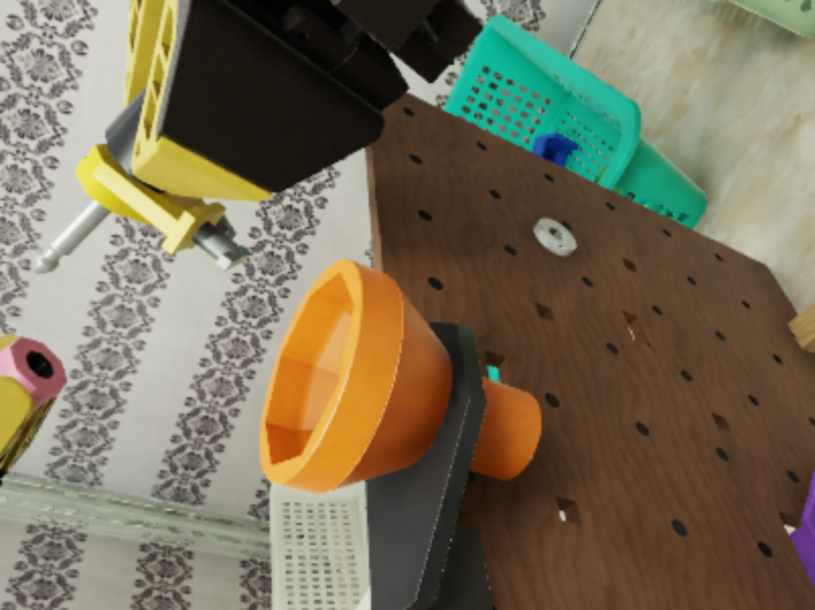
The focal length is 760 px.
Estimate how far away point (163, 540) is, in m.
1.006
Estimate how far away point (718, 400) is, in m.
0.313
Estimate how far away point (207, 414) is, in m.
0.961
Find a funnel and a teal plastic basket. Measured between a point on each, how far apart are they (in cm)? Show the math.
Funnel: pixel (374, 357), depth ~ 15.4 cm
Teal plastic basket: pixel (507, 57), depth ~ 74.3 cm
Offset across the image ~ 30.1 cm
Depth offset = 74.3 - 15.4 = 58.9 cm
Straight-line distance = sqrt(offset across the image**2 + depth offset**2) = sqrt(30.1**2 + 58.9**2) = 66.1 cm
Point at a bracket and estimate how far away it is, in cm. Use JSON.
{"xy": [404, 570], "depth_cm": 16.8}
